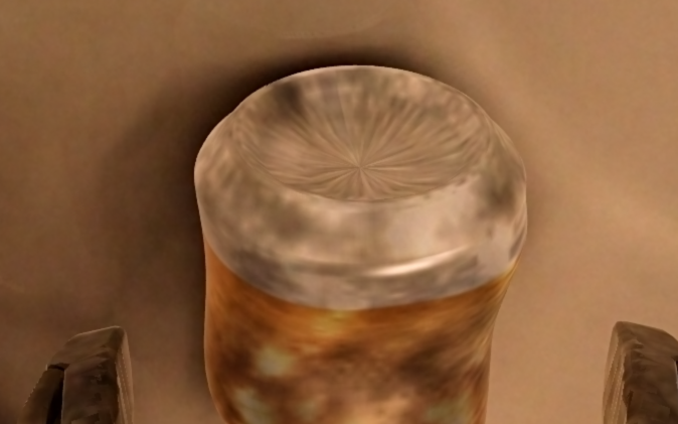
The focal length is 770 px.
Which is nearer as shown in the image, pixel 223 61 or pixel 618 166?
pixel 223 61

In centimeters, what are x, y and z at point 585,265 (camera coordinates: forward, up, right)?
(21.9, -1.5, 7.1)

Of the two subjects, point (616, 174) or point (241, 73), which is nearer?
point (241, 73)

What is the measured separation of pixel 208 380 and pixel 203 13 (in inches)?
2.90

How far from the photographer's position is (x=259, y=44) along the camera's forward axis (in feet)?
0.513

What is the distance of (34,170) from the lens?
162mm

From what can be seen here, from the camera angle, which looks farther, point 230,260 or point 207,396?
point 207,396

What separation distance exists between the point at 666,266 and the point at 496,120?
0.280 feet

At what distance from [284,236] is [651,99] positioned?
11.2cm

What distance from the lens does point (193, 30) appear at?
15.1cm

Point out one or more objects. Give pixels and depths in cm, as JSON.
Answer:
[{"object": "dented can", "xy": [380, 305], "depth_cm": 12.4}]

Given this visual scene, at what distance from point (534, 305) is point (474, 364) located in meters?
0.079

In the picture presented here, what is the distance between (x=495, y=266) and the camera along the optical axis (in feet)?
0.421

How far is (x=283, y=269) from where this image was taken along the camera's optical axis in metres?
0.121

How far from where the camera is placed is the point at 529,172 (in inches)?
7.61

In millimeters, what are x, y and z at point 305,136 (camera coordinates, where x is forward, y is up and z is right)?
(146, 14, -6)

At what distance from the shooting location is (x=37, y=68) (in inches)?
5.87

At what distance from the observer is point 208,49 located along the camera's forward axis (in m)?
0.155
